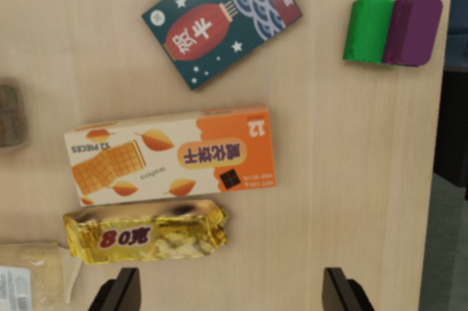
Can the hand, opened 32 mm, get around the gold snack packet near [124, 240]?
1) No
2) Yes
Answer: 1)
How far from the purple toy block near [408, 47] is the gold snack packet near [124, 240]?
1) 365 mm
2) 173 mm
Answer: 1)
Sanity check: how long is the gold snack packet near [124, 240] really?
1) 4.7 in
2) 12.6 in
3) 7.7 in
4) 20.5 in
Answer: 3)
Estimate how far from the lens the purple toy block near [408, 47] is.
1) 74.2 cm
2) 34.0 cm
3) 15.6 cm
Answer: 2)
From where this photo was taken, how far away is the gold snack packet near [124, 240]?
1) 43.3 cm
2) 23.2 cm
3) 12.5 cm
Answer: 1)
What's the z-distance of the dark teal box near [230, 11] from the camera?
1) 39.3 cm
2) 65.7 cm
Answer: 1)
